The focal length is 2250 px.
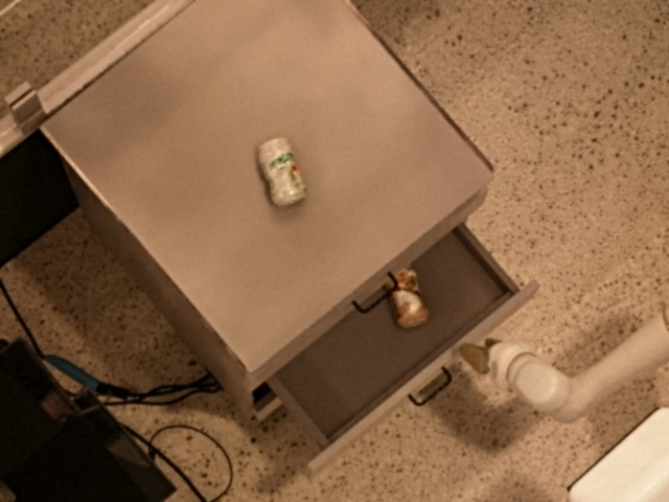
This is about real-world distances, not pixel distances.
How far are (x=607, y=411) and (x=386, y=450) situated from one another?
0.486m

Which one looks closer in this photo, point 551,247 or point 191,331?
point 191,331

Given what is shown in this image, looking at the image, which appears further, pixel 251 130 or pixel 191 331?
pixel 191 331

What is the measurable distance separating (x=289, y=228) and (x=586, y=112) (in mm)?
1133

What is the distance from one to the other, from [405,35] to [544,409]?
120.9cm

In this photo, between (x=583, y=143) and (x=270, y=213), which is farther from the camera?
(x=583, y=143)

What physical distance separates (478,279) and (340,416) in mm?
392

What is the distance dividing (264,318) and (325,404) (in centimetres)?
46.5

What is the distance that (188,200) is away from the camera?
4086 mm

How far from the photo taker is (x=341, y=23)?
13.641 feet

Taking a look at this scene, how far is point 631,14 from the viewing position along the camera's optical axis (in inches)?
197.72

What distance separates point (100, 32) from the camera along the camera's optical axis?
16.363 ft

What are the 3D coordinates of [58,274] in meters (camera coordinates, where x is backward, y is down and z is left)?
(-4.878, 0.051, 0.600)

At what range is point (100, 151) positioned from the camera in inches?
161.43

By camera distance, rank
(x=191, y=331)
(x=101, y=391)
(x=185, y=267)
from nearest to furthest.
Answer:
(x=185, y=267) → (x=191, y=331) → (x=101, y=391)

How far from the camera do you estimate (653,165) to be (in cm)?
495.4

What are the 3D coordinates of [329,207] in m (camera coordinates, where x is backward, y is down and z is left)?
(-4.089, -0.079, 0.009)

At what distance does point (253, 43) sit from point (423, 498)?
3.840 ft

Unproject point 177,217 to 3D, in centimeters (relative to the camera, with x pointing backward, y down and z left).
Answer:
(-407.9, -6.2, 28.5)

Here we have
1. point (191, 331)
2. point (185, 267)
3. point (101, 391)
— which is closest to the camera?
point (185, 267)

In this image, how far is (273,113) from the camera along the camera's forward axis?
4.121m

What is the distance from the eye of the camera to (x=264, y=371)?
13.675 feet

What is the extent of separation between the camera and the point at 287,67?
4.139m
